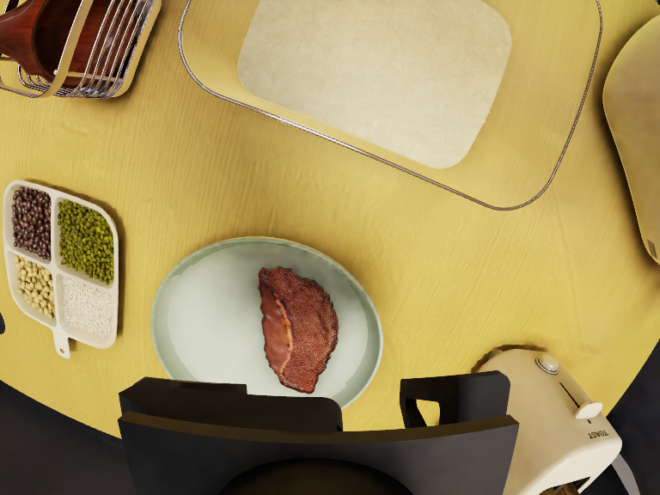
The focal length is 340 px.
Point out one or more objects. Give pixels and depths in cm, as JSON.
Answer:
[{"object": "brown meat slice", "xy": [311, 313], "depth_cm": 28.5}, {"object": "silver wire basket", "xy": [119, 87], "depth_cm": 20.2}, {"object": "clear box", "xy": [541, 34], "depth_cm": 17.0}]

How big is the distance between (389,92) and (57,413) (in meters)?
0.668

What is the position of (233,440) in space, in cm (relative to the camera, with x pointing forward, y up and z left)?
(6.7, -4.4, 2.2)

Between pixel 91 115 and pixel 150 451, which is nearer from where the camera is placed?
pixel 150 451

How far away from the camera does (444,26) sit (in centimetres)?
20.6

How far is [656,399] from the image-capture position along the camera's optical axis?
1.618 feet

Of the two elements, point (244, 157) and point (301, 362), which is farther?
point (301, 362)

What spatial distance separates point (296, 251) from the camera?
26.8 centimetres

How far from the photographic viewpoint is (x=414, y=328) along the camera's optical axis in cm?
31.8

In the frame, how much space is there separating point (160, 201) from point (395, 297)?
0.225 meters

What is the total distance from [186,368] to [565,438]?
0.359 m

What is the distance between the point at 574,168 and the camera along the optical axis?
0.267 metres

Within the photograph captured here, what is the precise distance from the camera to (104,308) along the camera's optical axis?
28.2cm

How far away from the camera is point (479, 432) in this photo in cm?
6.7

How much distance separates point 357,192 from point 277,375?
0.187m

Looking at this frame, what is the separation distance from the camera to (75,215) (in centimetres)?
24.6

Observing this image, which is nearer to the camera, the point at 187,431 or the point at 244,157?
the point at 187,431

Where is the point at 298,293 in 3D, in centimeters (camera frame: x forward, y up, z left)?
(27.4, -3.8, 2.6)
